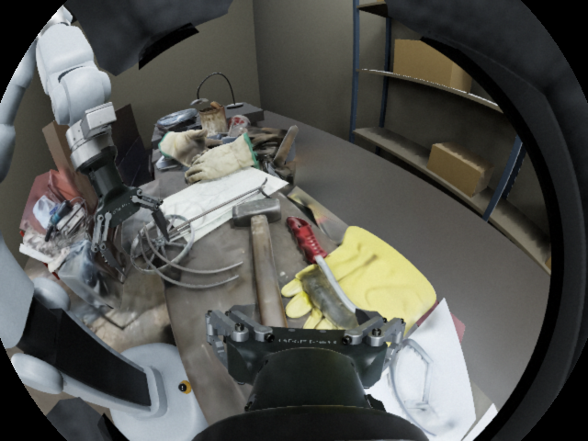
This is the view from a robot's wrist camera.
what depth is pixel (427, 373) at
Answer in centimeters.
Looks like 20.2 centimeters.
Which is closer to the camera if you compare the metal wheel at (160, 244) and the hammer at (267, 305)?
The hammer, by the look of it.
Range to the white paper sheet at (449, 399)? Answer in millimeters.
Somewhere near 168 millimeters.
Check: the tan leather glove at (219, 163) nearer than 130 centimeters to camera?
yes
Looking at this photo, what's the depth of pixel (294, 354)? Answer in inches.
Around 3.1 inches.
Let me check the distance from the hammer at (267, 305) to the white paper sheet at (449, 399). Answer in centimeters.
Around 30.0 centimeters.
